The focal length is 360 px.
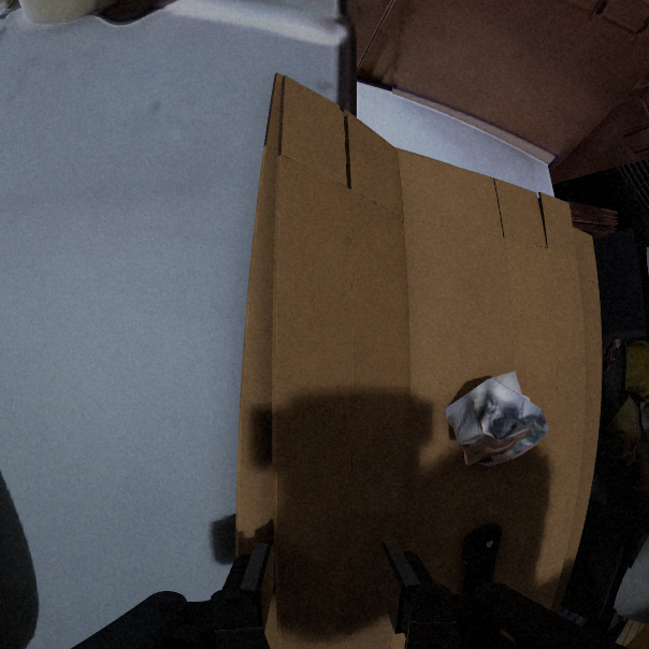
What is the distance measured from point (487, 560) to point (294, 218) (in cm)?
28.5

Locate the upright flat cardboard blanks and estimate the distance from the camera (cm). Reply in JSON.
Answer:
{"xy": [558, 27], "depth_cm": 19.1}

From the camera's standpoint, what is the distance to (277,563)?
140 millimetres

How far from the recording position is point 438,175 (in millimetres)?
255

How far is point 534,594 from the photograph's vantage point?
25.2 cm

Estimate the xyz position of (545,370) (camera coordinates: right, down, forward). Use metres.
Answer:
(0.189, 0.040, 0.269)

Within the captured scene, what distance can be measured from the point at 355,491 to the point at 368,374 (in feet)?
0.213

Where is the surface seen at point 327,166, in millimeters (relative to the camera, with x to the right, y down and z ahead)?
(2, -86, 184)

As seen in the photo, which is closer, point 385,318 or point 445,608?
point 445,608

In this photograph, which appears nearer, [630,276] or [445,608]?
[445,608]

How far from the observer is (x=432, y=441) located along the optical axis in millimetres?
229

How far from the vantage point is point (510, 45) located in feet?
0.758

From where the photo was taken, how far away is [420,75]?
11.83 inches

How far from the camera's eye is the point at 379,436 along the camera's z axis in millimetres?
200

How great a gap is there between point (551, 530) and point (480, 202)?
31.0 centimetres

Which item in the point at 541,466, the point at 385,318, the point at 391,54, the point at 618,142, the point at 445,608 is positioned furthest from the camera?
the point at 618,142

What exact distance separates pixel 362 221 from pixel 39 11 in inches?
12.21

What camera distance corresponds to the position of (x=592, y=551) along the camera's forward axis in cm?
35.5
